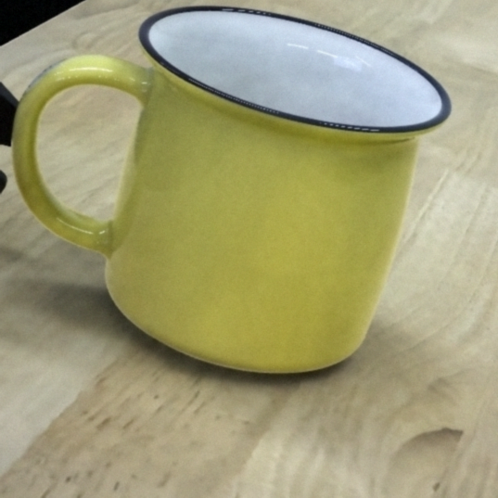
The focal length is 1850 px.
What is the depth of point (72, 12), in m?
0.829
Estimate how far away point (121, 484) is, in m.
0.480
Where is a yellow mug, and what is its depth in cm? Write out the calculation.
Position in the image: (275, 242)
Edges: (20, 99), (397, 243)
Apparent size = sqrt((397 - 20)^2 + (243 - 99)^2) = 404 px
True size ≈ 12.0 cm
Depth = focal length * true size / apparent size = 1850 * 12.0 / 404 = 55.0 cm
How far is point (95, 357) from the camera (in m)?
0.540
